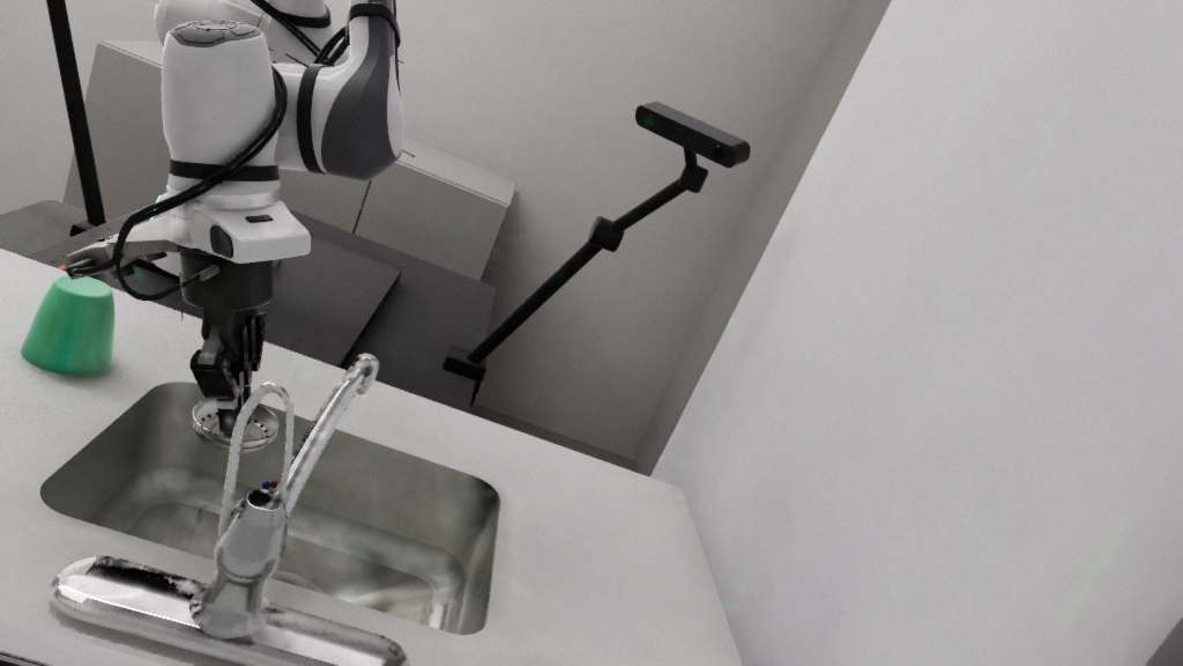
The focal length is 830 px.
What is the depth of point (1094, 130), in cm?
61.2
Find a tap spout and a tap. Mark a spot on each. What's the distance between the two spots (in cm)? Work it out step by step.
Tap spout: pixel (367, 370), depth ≈ 74.5 cm
Tap: pixel (261, 517), depth ≈ 55.4 cm
Gap across the image ≈ 9.2 cm
Depth gap = 74.5 - 55.4 = 19.1 cm
Straight-line distance = sqrt(gap across the image^2 + depth gap^2) = sqrt(9.2^2 + 19.1^2) = 21.2 cm
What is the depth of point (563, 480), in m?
1.006
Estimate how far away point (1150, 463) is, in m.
0.470
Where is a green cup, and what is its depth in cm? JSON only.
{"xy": [84, 309], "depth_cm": 78.8}
